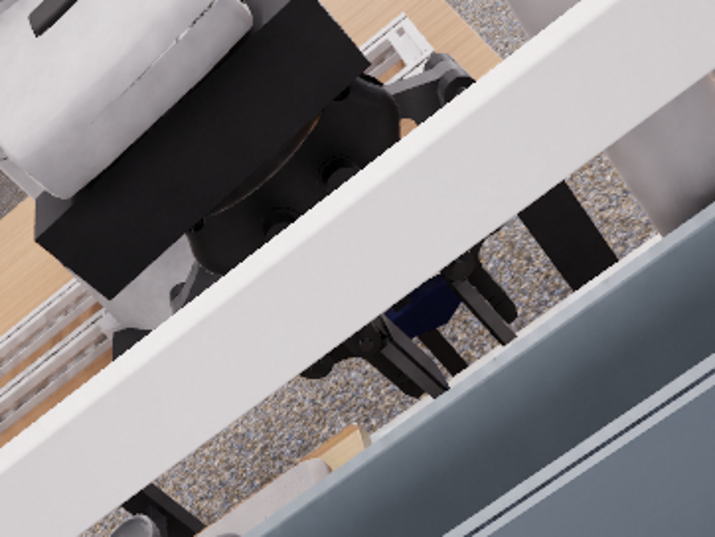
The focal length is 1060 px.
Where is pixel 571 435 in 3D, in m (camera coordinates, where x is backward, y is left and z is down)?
(-0.224, -0.046, 0.036)

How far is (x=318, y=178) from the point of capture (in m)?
0.347

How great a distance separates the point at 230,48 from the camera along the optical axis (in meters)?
0.248

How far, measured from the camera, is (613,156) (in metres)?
0.218

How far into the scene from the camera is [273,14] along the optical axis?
253 mm

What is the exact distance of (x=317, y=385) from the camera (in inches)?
60.99

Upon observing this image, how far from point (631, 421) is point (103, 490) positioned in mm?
87

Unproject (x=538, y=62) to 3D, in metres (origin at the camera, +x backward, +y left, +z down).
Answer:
(-0.136, -0.023, -0.026)

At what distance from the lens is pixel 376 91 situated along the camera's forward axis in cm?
34.2

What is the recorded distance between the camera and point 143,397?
0.490 feet

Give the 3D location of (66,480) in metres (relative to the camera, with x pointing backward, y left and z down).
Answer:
(-0.154, 0.042, 0.031)

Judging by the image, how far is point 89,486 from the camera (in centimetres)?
15.5

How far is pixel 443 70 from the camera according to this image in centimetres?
35.0

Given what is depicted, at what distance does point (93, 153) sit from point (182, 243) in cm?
38.4
